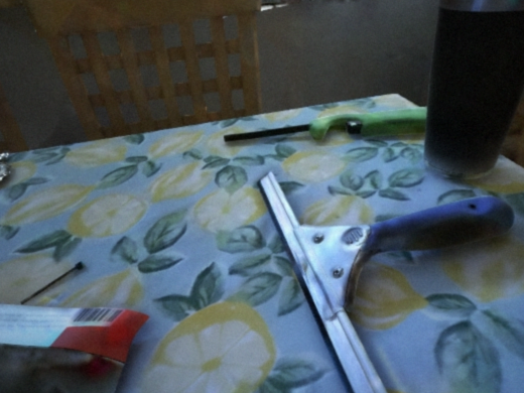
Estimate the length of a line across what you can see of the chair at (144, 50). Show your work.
Real size ≈ 37.6 cm
Edge pixels: (55, 62), (256, 36)
Apparent size = √((256 − 55)² + (62 − 36)²) = 203 px
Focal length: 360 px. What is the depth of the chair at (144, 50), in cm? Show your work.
Distance = focal length × real size / apparent size = 360 × 37.6 / 203 = 66.7 cm
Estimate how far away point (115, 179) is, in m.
0.420
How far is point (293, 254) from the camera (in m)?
0.288
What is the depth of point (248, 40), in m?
0.670
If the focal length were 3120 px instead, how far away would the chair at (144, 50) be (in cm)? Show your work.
Distance = focal length × real size / apparent size = 3120 × 37.6 / 203 = 577.9 cm
